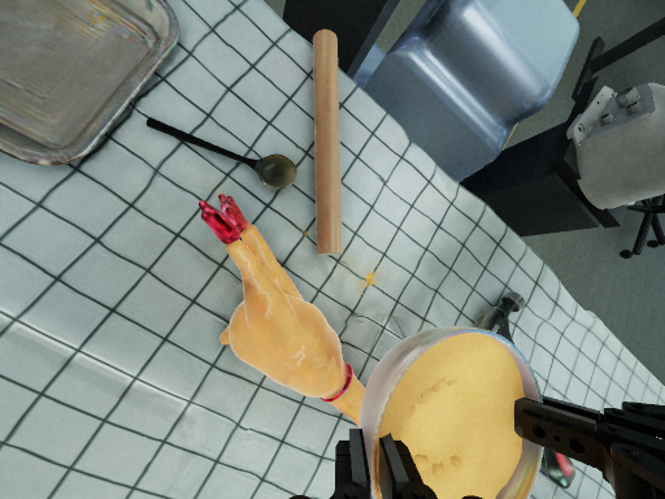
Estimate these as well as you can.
Prompt: please estimate depth for the dark spoon seen at (283, 176)
Response: 27.2 centimeters

Prompt: So how far away from us is the surface at (587, 198) in this picture?
Response: 42.9 centimeters

Prompt: Depth estimate for the wooden rolling pin seen at (330, 104), please.
Response: 27.5 centimeters

Prompt: From the dark spoon seen at (283, 176), how far is the orange rubber chicken seen at (278, 313)?
Response: 14.5 centimeters

